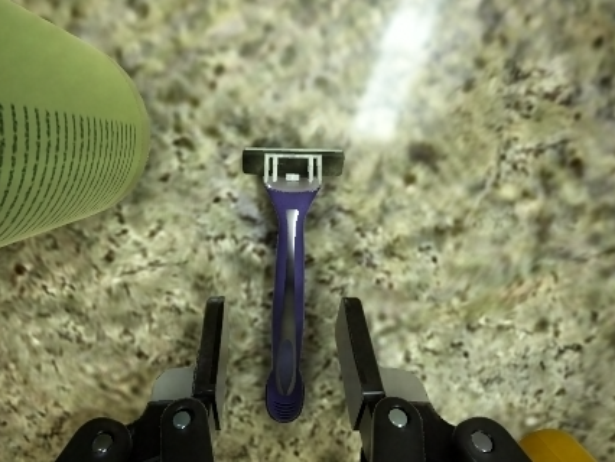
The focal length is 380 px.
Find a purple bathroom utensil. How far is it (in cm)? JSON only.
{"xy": [289, 295], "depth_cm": 14.5}
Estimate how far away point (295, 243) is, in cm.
14.2
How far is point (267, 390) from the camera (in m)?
0.166
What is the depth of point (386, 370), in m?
0.111
